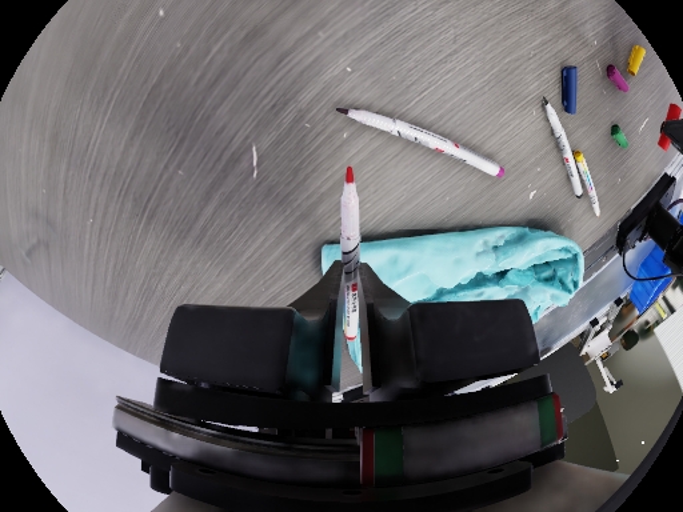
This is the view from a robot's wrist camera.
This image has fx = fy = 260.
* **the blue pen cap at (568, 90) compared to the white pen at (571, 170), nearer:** blue pen cap
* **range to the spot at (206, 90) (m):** 0.118
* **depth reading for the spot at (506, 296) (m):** 0.253
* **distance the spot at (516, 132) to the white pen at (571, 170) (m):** 0.083
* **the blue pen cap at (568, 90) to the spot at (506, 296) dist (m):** 0.225
